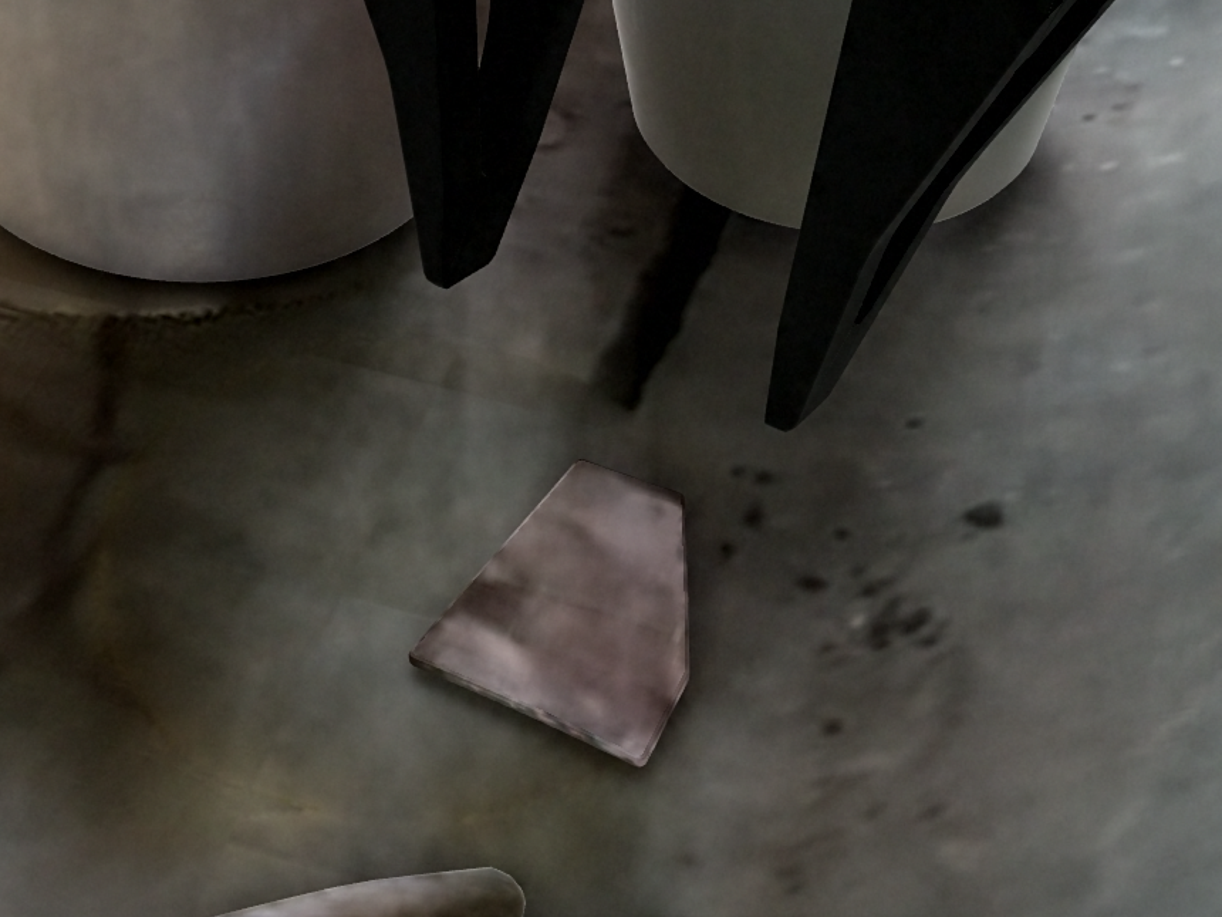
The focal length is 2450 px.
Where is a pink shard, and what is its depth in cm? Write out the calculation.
Location: (507, 639)
Edge pixels: (493, 555), (688, 643)
Span in pixels = sqrt((688 - 493)**2 + (643 - 555)**2) = 214 px
Real span ~ 3.1 cm
Distance = focal length * real span / span in pixels = 2450 * 3.1 / 214 = 35.5 cm
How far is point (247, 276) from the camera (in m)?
0.39
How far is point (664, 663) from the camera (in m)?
0.34
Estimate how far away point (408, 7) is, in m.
0.28
